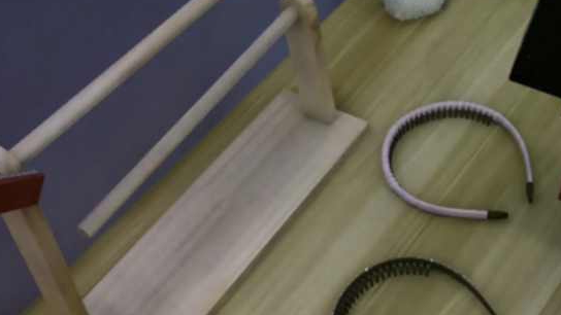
Does the lilac headband at (x=446, y=105) fall at a range of less than 200 cm from the camera? Yes
Report the depth value at pixel (x=318, y=118). Around 80.2 cm
Along the viewing direction, how far away is pixel (x=285, y=131)? Around 80.3 cm
Depth check: which is nearer the camera, the black headband at (x=417, y=261) or pixel (x=187, y=6)? Pixel (x=187, y=6)
